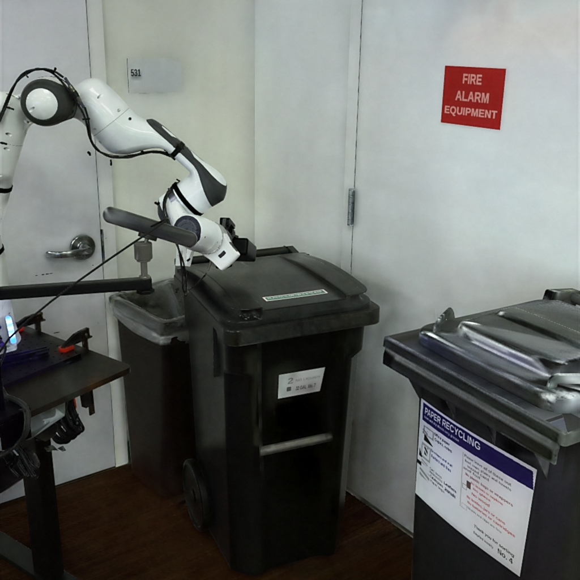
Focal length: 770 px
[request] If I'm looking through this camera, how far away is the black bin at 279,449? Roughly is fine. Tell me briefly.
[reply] It's 2.3 metres away.
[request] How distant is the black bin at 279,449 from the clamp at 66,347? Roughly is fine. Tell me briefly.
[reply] It comes to 0.7 metres.
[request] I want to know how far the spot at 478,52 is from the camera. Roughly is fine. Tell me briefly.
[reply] I'd estimate 2.0 metres.
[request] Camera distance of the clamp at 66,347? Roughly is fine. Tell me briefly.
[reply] Roughly 2.0 metres.
